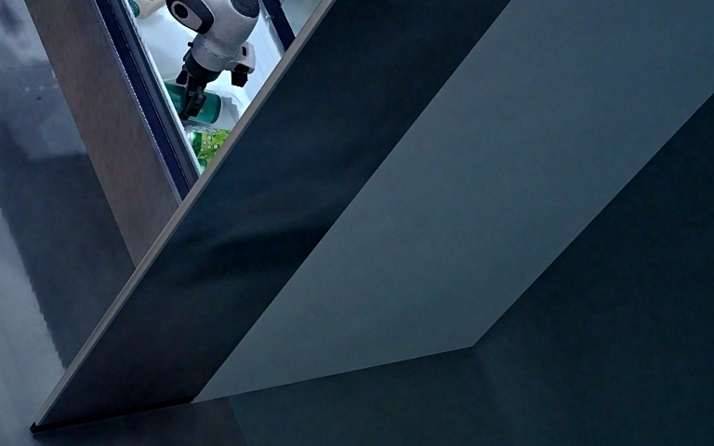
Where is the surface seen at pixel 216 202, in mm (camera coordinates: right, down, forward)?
(-257, -38, 4016)

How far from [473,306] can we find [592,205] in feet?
1.375

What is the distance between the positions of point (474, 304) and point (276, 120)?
53.15 inches

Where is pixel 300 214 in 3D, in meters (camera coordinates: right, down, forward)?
(-0.108, -0.017, 4.215)

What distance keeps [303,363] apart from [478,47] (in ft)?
4.124

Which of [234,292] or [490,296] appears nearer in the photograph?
[234,292]

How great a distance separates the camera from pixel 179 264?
164.99 inches

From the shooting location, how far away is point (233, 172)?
3938 mm

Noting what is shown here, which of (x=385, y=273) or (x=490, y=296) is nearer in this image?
(x=385, y=273)

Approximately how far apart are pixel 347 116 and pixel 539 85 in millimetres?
429

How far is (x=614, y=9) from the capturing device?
399.6 cm

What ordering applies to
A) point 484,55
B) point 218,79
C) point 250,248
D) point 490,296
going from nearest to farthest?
point 484,55 → point 250,248 → point 218,79 → point 490,296

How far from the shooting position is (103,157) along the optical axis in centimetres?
434.4

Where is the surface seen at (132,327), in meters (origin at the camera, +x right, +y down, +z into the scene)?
(-0.445, 0.207, 4.363)

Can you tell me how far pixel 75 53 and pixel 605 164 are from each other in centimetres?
113.4

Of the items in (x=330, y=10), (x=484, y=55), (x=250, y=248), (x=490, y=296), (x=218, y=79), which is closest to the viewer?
(x=330, y=10)

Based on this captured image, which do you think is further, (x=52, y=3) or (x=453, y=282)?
(x=453, y=282)

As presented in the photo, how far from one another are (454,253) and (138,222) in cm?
78.6

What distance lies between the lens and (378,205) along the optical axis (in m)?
4.333

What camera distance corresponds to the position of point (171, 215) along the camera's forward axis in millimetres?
4153

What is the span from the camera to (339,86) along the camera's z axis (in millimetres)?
3814

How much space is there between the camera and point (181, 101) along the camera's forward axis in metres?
4.445

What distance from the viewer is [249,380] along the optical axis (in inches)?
192.49
